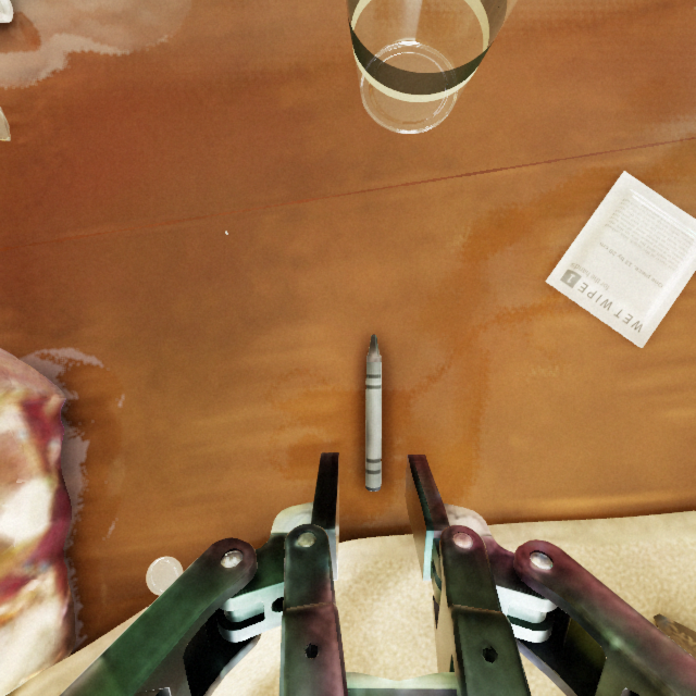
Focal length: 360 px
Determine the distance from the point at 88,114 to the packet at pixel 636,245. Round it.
32 cm

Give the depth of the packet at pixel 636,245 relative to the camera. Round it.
20 cm

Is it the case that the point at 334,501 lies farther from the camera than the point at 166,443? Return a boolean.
False

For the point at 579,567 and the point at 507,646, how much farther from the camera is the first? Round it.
2 cm

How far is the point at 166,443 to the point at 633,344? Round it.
26 cm

